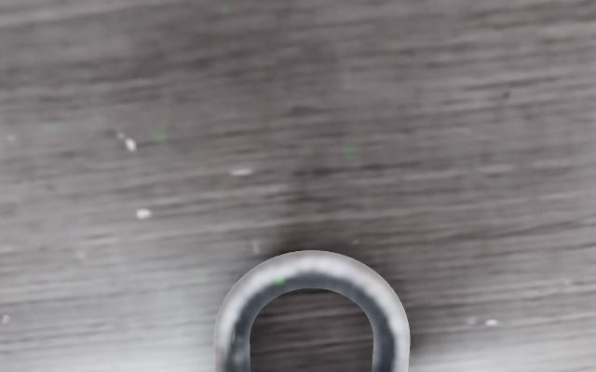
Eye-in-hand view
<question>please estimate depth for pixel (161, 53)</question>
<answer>8.7cm</answer>
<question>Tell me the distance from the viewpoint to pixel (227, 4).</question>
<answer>8.5cm</answer>
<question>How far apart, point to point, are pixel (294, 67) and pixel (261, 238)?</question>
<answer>3.5cm</answer>
